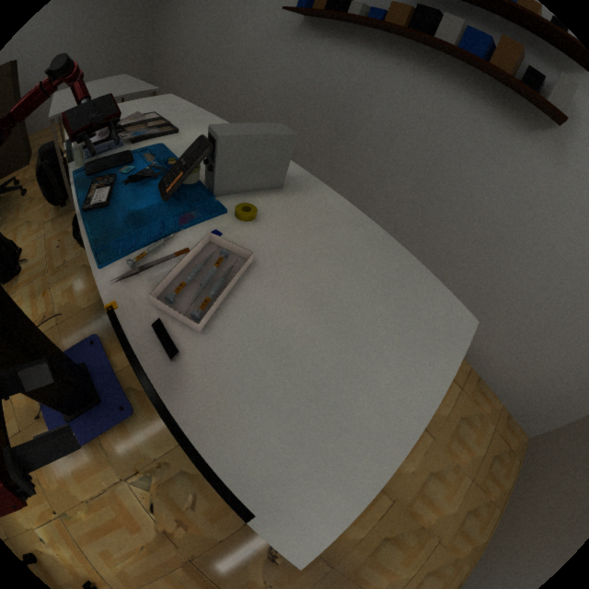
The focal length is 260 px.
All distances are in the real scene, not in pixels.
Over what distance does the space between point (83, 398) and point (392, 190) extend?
1787 mm

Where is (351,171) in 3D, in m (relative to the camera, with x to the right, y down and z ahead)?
(0.351, -0.762, 1.487)

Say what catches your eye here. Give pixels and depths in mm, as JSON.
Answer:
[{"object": "blue silicone work mat", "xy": [147, 221], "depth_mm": 467}, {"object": "black rectangular tray", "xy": [166, 128], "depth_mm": 756}, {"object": "disassembled phone", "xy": [109, 181], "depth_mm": 506}]

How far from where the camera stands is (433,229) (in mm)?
1277

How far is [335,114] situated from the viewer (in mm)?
1343

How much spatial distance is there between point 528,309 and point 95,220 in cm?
177.0

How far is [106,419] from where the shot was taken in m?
0.76

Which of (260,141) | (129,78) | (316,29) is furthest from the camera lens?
(129,78)

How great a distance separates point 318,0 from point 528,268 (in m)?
1.82

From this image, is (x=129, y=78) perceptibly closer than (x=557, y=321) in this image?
No

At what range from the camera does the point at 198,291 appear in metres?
0.40

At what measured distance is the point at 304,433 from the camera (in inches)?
12.52

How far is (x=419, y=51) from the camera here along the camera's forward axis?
2.597ft

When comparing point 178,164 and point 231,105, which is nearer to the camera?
point 178,164

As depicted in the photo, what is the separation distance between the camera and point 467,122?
85.4 centimetres

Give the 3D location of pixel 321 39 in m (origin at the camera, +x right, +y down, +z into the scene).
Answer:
(0.168, -1.576, 1.074)

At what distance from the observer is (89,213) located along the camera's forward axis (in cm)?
44.2

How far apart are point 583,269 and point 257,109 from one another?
7.876 feet
